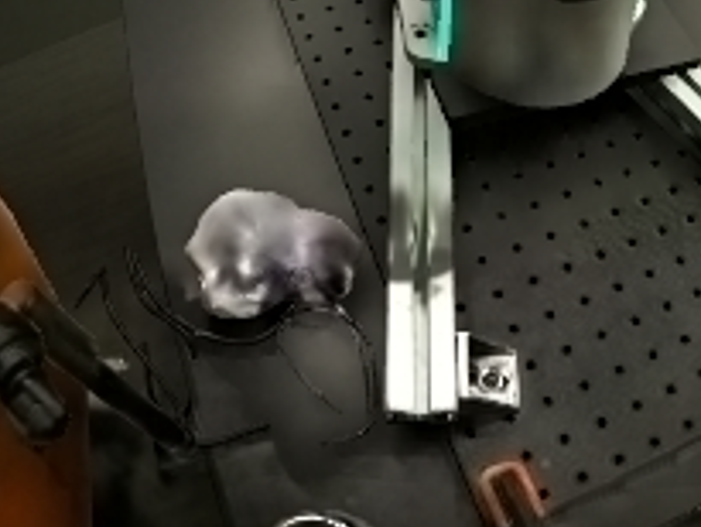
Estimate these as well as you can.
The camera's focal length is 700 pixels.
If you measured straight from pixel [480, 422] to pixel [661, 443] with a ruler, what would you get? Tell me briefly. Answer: Best guess: 11.3 centimetres.
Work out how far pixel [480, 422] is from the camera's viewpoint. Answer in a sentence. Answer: That's 40.5 centimetres.
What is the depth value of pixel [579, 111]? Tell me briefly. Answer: Roughly 49.5 centimetres from the viewpoint.
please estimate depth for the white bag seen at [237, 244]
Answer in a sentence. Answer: The depth is 42.8 centimetres.
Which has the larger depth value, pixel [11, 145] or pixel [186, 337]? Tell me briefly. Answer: pixel [11, 145]
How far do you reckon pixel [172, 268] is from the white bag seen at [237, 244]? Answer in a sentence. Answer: My estimate is 7.3 centimetres.
